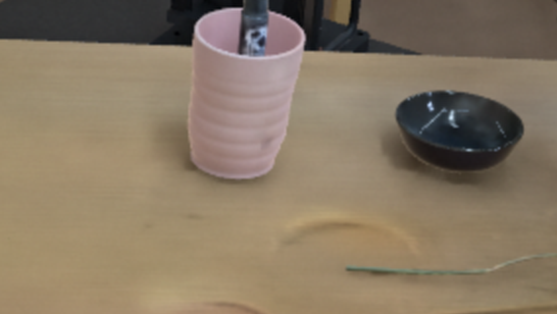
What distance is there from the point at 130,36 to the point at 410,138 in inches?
39.77

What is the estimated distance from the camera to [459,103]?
248.9 cm

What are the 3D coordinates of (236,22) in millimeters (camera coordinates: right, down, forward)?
(-30, -95, 2417)

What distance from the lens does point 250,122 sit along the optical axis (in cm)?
237.8

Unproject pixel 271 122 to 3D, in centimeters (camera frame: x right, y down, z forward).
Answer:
(-0.5, -2.4, 238.6)

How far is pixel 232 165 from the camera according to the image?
2397mm

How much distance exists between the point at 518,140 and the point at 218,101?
8.75 inches

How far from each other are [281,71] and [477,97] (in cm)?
18.9

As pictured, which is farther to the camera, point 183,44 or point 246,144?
point 183,44

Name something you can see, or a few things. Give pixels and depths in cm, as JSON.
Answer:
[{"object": "pink cup", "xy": [232, 140], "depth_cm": 238.4}, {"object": "black marker", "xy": [252, 12], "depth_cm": 236.5}, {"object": "black dish", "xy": [442, 128], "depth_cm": 247.9}]

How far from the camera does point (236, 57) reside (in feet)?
7.711

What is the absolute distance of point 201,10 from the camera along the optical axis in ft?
10.961

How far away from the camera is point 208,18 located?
7.879 ft

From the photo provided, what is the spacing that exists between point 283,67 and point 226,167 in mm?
88

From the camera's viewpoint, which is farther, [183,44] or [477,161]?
[183,44]

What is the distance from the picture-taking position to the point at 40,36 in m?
3.383

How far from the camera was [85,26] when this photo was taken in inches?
134.29
